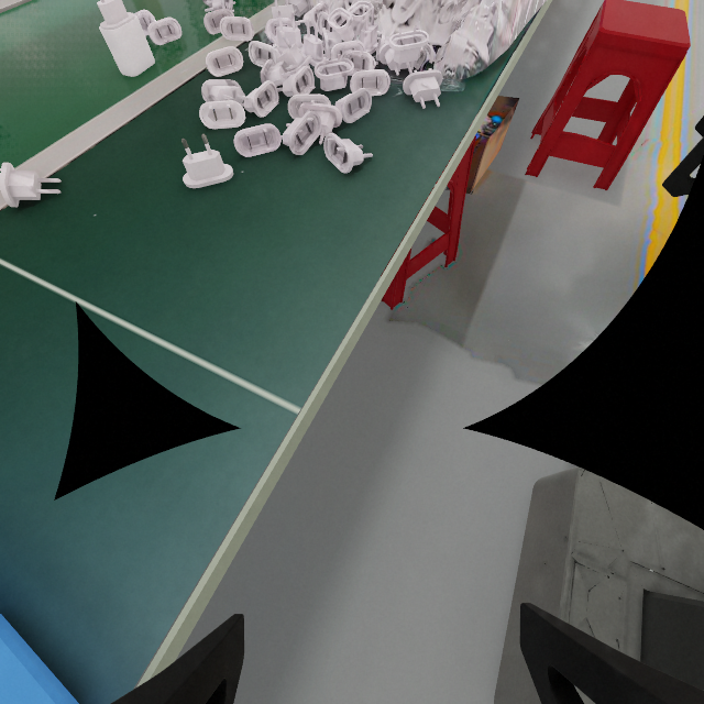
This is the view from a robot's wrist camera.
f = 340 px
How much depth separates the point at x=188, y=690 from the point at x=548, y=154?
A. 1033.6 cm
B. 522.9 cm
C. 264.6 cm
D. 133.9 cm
D. 133.9 cm
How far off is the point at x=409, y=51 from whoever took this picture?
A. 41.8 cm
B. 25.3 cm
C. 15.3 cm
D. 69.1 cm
A. 41.8 cm
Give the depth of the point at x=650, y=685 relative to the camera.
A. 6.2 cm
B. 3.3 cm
A. 6.2 cm
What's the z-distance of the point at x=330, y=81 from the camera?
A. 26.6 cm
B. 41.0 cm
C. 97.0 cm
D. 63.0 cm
B. 41.0 cm
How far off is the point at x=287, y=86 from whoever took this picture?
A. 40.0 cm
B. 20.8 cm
A. 40.0 cm
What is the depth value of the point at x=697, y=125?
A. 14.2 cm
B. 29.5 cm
B. 29.5 cm
